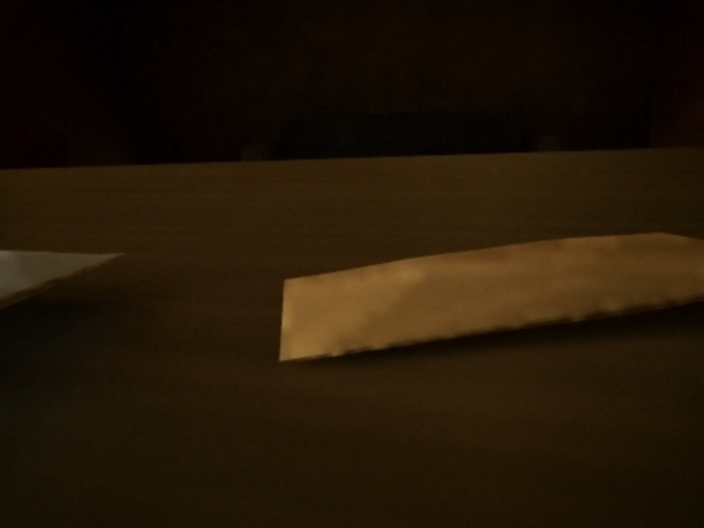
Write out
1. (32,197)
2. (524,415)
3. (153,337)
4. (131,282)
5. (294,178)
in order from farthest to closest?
(294,178), (32,197), (131,282), (153,337), (524,415)

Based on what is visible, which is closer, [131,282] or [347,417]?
[347,417]

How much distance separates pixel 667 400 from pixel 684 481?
0.032 meters

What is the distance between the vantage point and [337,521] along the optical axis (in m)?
0.098

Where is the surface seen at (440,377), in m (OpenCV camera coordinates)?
(0.022, 0.028, 0.150)

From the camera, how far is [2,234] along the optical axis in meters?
0.383

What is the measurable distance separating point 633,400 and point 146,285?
18.6 cm

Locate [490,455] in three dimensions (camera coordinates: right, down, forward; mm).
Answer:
(26, 36, 115)

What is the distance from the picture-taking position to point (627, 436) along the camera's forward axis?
4.71 inches

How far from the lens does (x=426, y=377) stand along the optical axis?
0.492ft

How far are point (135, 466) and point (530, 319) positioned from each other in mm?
109

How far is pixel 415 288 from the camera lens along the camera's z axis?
188 millimetres

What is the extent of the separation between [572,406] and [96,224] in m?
0.356

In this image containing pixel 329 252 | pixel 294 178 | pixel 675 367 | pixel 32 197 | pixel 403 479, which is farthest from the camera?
pixel 294 178

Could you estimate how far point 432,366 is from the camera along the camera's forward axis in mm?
156

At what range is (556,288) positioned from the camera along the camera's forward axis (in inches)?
7.06

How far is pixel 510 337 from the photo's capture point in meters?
0.174

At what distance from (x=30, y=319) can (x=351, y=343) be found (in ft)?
0.388

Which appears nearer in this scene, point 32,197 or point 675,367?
point 675,367

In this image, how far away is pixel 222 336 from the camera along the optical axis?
185 millimetres

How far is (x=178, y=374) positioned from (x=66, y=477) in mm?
47

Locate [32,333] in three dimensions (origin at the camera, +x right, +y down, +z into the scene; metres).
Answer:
(-0.102, 0.022, 0.194)

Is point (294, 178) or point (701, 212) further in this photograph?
point (294, 178)
